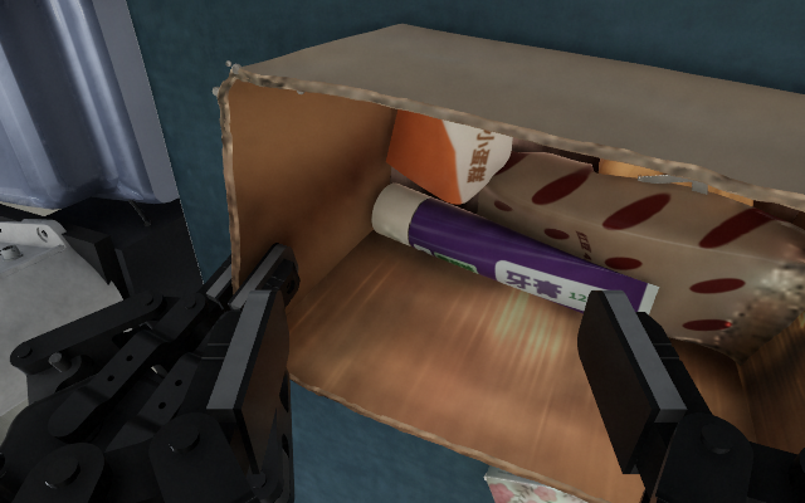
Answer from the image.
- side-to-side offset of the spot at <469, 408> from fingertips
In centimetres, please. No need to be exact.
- Roughly 2 centimetres to the right.
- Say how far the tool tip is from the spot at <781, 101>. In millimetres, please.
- That's about 192 millimetres.
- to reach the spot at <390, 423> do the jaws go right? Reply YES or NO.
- NO
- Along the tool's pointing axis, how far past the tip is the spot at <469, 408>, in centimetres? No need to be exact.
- 4 centimetres along the approach axis.
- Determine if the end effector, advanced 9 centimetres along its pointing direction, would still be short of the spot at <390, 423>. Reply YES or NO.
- NO
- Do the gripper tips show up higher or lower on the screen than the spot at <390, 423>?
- In the image, the gripper tips appear higher than the spot at <390, 423>.
